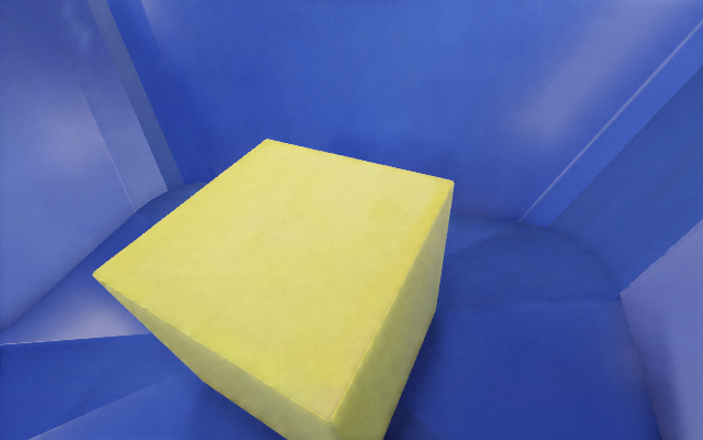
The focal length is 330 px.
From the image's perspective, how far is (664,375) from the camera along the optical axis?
93mm

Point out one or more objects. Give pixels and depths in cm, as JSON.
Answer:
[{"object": "yellow block", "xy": [321, 284], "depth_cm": 6.1}]

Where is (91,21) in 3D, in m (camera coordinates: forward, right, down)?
(0.189, -0.149, -0.114)

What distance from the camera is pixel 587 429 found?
0.292 feet

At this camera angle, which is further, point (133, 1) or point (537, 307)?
point (133, 1)

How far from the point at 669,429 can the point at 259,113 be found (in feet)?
0.639

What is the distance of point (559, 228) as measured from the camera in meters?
0.139

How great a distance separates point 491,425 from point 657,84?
137 millimetres

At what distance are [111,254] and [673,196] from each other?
9.12 inches

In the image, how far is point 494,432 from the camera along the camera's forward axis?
3.56 inches

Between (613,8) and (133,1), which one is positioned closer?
(613,8)

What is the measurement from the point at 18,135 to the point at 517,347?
8.94 inches

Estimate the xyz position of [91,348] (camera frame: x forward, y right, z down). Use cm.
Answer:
(12.1, -9.5, 4.7)

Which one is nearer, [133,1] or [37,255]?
[37,255]

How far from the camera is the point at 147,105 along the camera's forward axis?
0.629 feet

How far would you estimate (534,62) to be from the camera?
137 mm

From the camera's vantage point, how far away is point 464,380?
101 mm

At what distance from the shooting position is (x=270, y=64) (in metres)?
0.172
